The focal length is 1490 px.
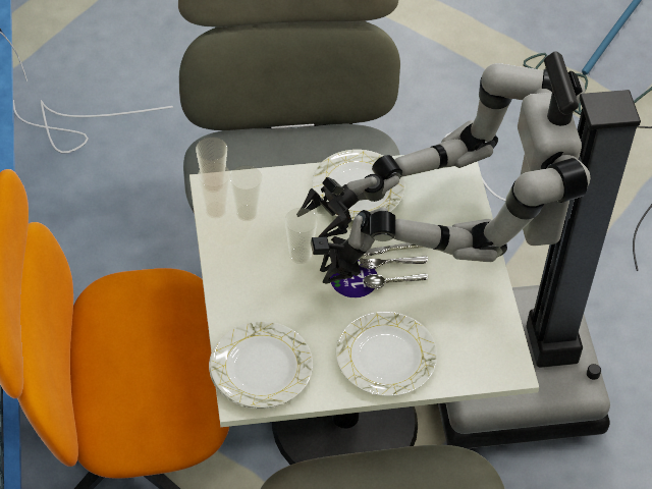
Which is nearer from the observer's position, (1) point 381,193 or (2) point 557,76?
(2) point 557,76

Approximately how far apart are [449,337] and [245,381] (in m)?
0.535

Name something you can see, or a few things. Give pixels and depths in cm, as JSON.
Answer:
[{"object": "metal spoon", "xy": [376, 280], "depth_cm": 386.0}, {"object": "clear drinking glass", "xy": [218, 196], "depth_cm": 389.9}, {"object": "white marbled plate", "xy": [251, 376], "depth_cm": 366.9}]

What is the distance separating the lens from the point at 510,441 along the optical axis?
171.67 inches

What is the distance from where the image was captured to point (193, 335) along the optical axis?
158.89 inches

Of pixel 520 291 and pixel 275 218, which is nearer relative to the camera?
pixel 275 218

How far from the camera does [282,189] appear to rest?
4.055 metres

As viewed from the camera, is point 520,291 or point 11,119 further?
point 11,119

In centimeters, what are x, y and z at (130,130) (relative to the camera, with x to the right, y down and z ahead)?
(-67.7, -39.4, 516.5)

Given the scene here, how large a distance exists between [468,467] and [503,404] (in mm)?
527

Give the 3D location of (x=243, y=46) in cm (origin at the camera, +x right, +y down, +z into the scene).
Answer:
(-24.0, -58.0, 435.3)

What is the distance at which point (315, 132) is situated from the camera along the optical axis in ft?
14.889

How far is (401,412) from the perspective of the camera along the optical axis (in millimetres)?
4475

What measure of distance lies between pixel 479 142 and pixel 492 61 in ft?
5.101

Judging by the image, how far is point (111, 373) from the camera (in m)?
3.973

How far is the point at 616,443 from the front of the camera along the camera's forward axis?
444.9 centimetres

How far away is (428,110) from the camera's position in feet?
17.269

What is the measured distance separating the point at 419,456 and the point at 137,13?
239.6 centimetres
